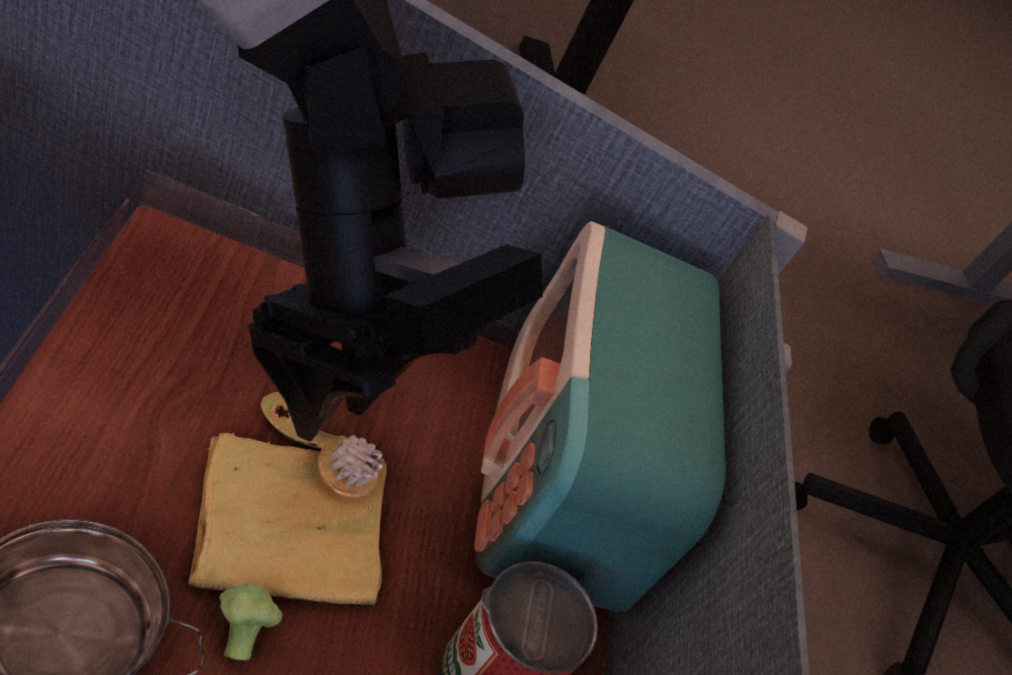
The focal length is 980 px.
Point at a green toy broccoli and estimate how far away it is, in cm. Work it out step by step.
Pixel: (244, 616)
Edge pixels: (248, 584), (253, 645)
Size in pixels = sqrt((253 - 248)**2 + (645 - 584)**2) = 61 px
True size ~ 3.3 cm
Depth = focal length * true size / size in pixels = 980 * 3.3 / 61 = 53.0 cm
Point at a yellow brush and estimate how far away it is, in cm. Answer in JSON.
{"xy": [359, 476], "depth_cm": 60.3}
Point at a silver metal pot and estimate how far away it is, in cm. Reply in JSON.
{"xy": [75, 650], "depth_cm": 50.2}
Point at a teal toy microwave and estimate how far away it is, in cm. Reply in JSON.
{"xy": [605, 403], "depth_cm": 56.2}
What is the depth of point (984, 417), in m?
1.53
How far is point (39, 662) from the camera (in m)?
0.49
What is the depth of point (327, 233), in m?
0.52
